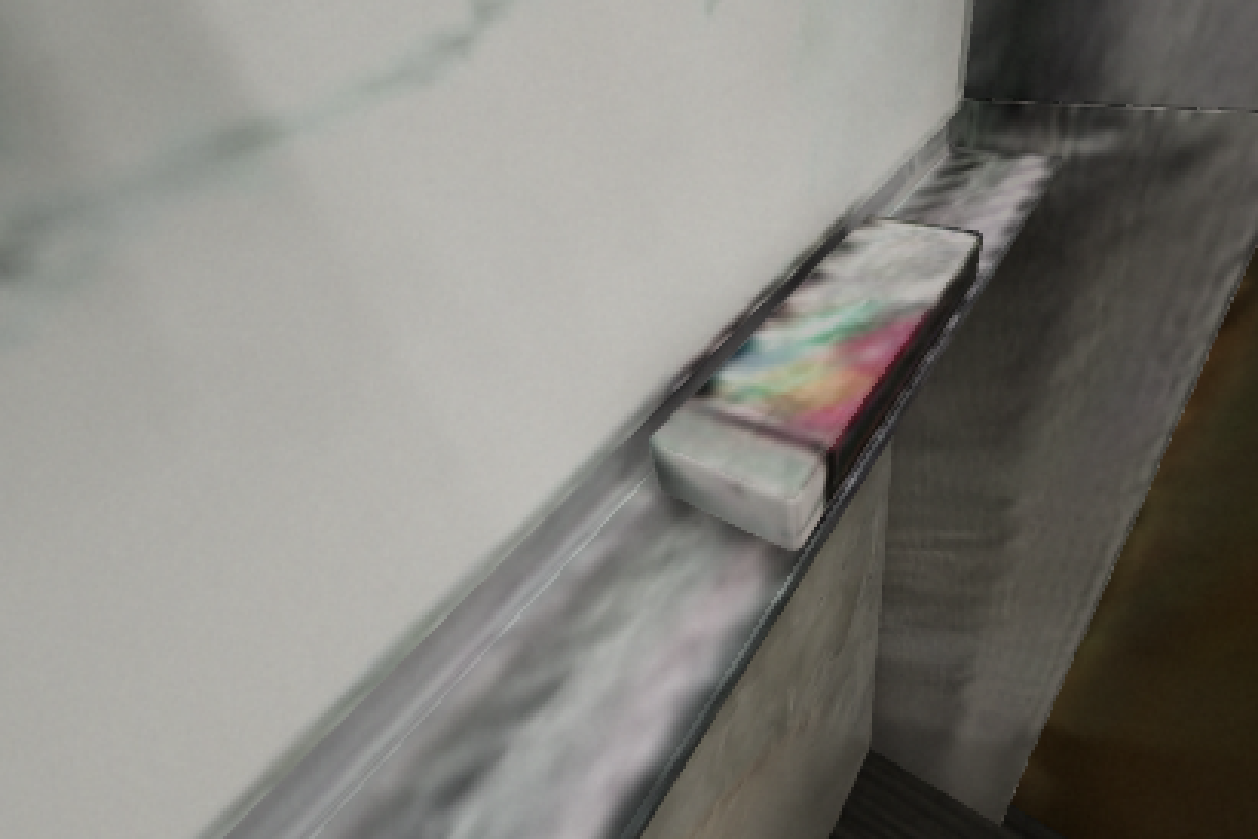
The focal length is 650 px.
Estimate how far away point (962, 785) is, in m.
0.79
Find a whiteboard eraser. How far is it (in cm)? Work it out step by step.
Pixel: (867, 326)
Endpoints: (762, 322), (890, 407)
Size in the image = sqrt((890 - 762)^2 + (407 - 322)^2) = 154 px
Real size: about 4.8 cm
Distance from the camera = focal length * real size / size in the image = 650 * 4.8 / 154 = 20.3 cm
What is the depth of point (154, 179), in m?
0.08
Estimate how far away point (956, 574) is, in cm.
57.0
